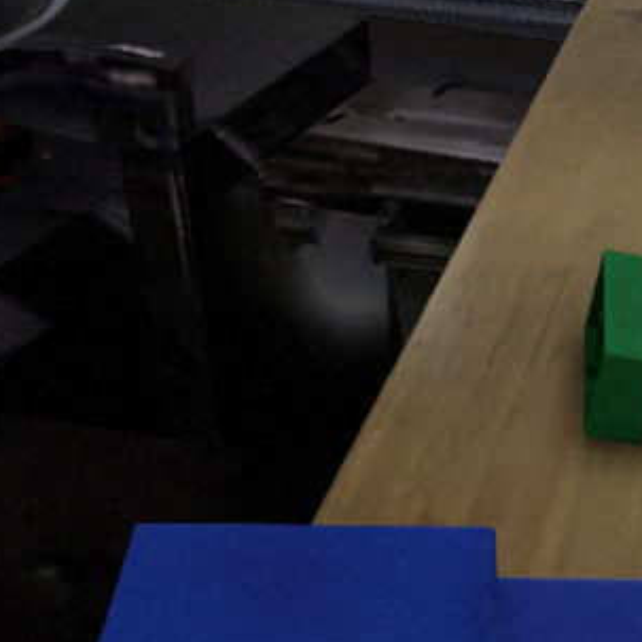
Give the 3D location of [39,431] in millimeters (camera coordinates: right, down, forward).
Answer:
(-374, 149, 1764)

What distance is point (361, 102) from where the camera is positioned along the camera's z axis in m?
1.290

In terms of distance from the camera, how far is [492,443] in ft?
1.274

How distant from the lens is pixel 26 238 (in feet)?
1.299

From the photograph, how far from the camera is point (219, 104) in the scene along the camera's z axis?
0.475 metres

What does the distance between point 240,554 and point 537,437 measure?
0.268 meters

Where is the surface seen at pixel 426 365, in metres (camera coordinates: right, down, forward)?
(0.035, 0.015, 0.427)

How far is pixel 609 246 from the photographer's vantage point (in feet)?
1.601

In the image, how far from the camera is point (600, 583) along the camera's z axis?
0.128 metres

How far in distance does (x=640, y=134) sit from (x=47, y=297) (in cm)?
29.4

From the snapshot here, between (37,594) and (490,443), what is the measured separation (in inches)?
47.06

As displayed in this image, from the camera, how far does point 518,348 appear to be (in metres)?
0.432

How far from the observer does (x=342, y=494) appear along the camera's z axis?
1.225 ft

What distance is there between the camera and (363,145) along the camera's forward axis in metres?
1.205

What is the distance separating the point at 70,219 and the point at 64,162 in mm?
43

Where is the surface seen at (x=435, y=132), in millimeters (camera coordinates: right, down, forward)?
(108, -176, 1219)
